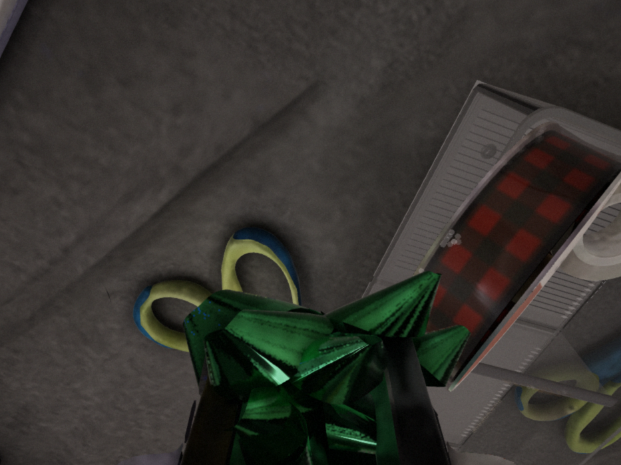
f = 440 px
Need the farther of the ribbon spool seen at <497, 245> and the point at <232, 90> from the camera.
point at <232, 90>
Is it the point at <285, 330> or the point at <126, 116> that's closer to the camera?
point at <285, 330>
What's the range from the camera to the green bow seen at <329, 426>? I need it in meters.
0.082
What distance is the point at <25, 368> from the camera at? I need it in meters.
0.254
How far would I have to move to get from the green bow seen at <329, 426> to the ribbon spool seen at <497, 245> in a straight line? I need it in meters.
0.067
Range to the point at <137, 6>? I need it in meters.
0.158
Where along the depth axis is the point at <40, 89>, counting from the camera? I need it in meters.
0.174
